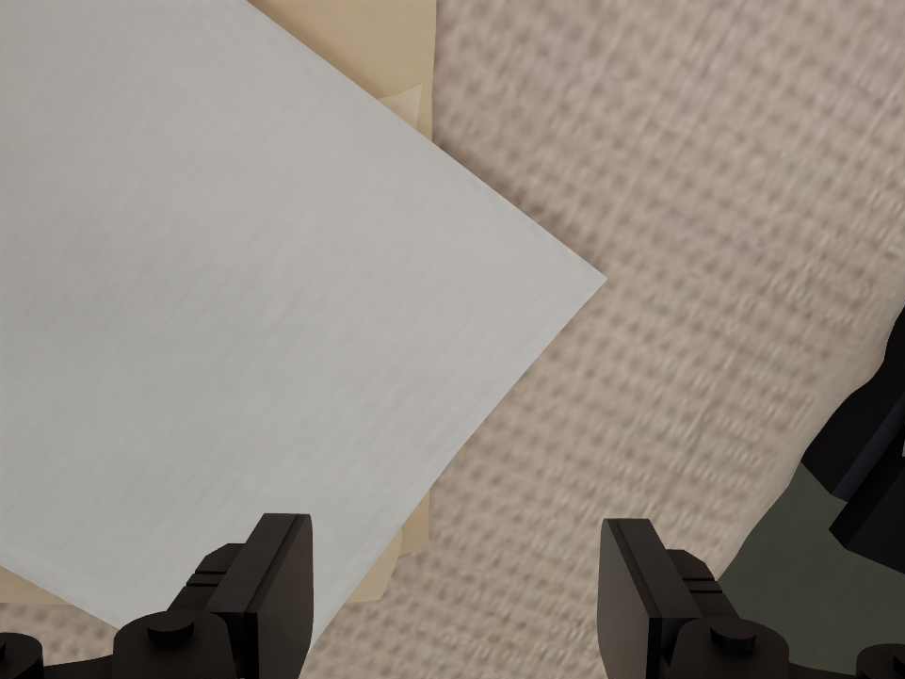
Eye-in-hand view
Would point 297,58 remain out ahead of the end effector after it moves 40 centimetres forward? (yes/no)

No.

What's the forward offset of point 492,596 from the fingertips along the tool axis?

Approx. 24.9 centimetres.

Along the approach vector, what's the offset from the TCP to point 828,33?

Close to 21.7 centimetres.

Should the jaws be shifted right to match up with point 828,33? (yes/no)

Yes.

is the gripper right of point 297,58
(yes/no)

Yes.

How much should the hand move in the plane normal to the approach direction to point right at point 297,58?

The sideways and vertical offset from the gripper's axis to point 297,58 is 5.3 centimetres to the left and 9.7 centimetres up.

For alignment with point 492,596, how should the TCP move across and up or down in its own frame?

Shift 1.2 centimetres to the right and 11.8 centimetres down.

